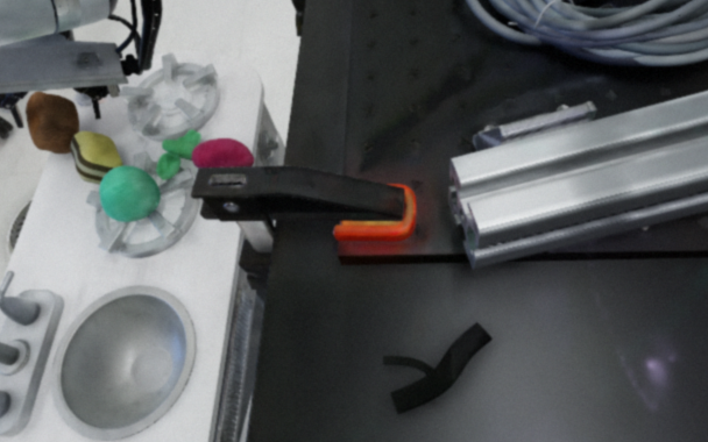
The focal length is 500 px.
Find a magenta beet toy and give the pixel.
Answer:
[189, 147]

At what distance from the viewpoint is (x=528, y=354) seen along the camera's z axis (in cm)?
21.9

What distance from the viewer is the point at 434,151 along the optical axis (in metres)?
0.27

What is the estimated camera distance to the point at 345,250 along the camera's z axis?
0.801 ft

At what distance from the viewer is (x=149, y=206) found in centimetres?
55.7

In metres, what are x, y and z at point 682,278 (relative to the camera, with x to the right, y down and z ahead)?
(0.145, 0.026, 0.226)

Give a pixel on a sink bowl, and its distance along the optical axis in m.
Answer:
[97,373], 0.554 m

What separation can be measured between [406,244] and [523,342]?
0.223 ft

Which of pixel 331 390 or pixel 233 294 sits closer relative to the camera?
pixel 331 390

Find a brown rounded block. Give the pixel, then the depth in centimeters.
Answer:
(63, 118), 62.7 centimeters

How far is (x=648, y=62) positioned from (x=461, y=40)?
0.320 feet

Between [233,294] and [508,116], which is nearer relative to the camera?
[508,116]

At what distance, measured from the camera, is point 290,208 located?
243mm

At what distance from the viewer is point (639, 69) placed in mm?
273

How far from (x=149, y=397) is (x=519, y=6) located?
529 millimetres

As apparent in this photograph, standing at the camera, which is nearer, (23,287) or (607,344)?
(607,344)

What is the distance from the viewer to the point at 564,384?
0.694ft

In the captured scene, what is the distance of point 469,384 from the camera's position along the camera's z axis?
217 mm

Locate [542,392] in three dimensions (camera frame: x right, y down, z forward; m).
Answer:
(0.079, 0.073, 0.211)

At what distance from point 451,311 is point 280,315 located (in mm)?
83

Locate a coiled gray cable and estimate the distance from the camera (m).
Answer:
(666, 40), 0.249 m
